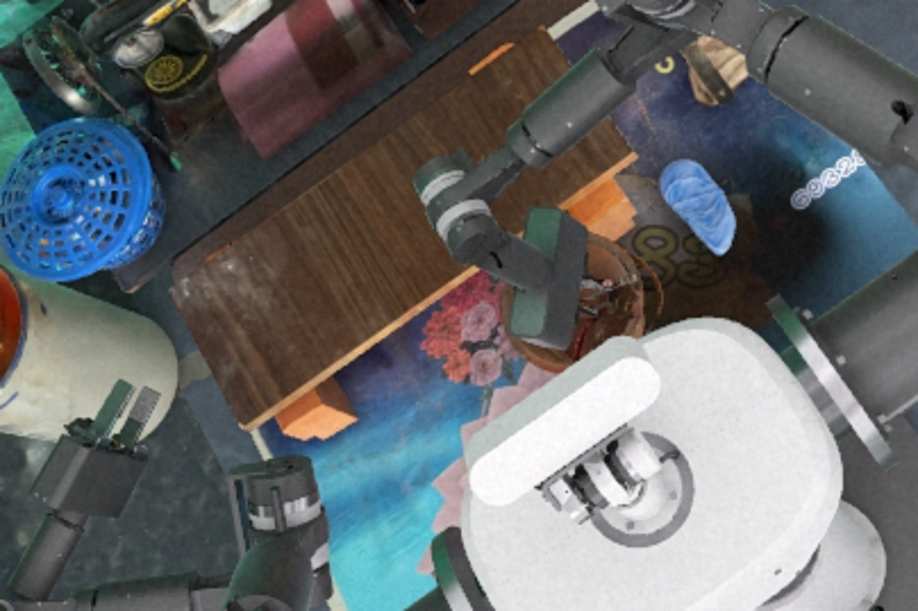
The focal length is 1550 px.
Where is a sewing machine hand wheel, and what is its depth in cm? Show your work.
Pixel: (80, 96)
Endpoints: (30, 29), (99, 98)
Span in the image = √((99 − 30)² + (98 − 29)²) = 98 px
Real span ≈ 13.3 cm
Depth = focal length × real span / span in the image = 1550 × 13.3 / 98 = 210.4 cm
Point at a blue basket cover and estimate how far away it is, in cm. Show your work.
Pixel: (37, 203)
Endpoints: (10, 261), (128, 143)
Span in the image = √((128 − 10)² + (261 − 143)²) = 167 px
Real span ≈ 21.9 cm
Depth = focal length × real span / span in the image = 1550 × 21.9 / 167 = 203.3 cm
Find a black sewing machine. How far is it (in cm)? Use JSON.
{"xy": [157, 17], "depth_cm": 207.0}
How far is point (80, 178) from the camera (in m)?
2.05
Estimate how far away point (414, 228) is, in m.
1.93
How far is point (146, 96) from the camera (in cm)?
223.3
